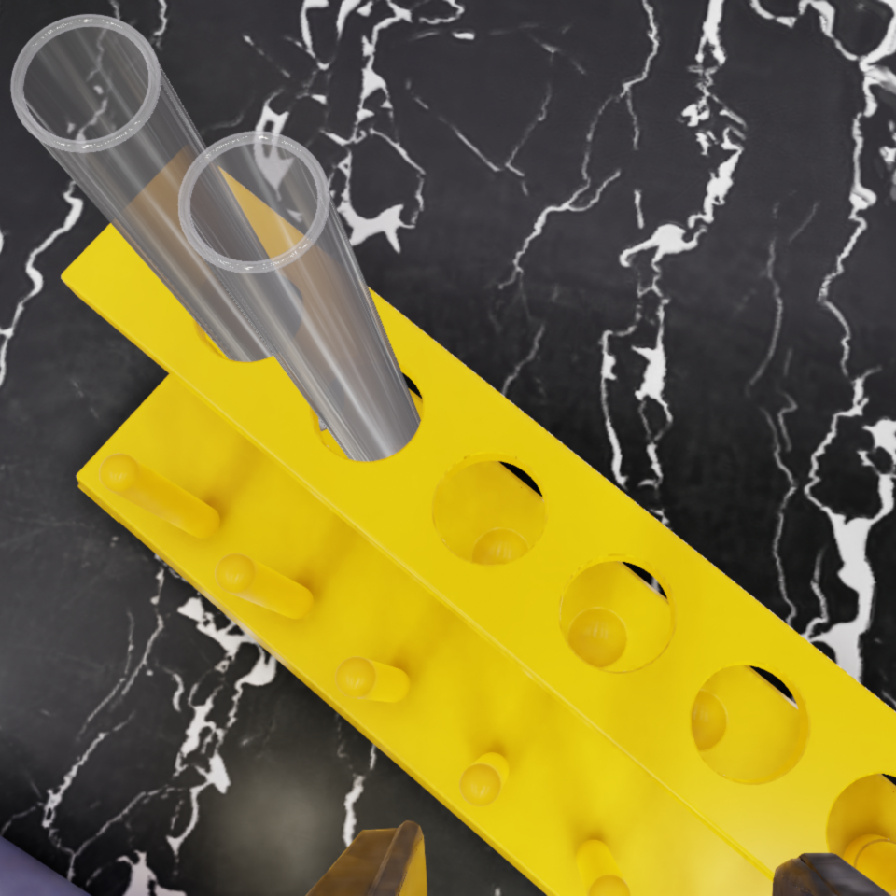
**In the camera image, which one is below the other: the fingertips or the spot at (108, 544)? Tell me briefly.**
In the camera image, the fingertips are below the spot at (108, 544).

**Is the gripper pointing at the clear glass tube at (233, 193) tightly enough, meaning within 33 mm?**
no

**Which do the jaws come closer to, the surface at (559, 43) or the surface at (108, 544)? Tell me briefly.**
the surface at (108, 544)

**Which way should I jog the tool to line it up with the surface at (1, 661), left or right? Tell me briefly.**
left

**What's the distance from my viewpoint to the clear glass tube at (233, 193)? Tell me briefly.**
About 162 mm.

